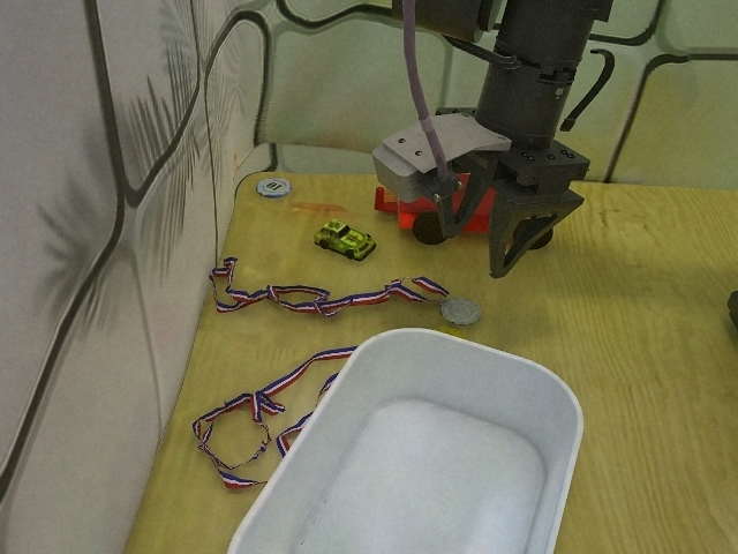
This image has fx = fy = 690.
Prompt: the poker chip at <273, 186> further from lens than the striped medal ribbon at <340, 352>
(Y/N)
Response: Y

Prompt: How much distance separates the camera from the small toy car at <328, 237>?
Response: 27.0 inches

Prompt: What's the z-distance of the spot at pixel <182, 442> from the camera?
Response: 19.8 inches

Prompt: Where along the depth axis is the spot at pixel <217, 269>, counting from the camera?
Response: 25.4 inches

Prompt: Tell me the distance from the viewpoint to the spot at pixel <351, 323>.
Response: 23.9 inches

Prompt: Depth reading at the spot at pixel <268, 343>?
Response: 23.1 inches

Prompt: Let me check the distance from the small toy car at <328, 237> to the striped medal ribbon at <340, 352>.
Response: 6.0 inches

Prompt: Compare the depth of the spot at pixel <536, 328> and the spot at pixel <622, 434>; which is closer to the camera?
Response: the spot at pixel <622, 434>

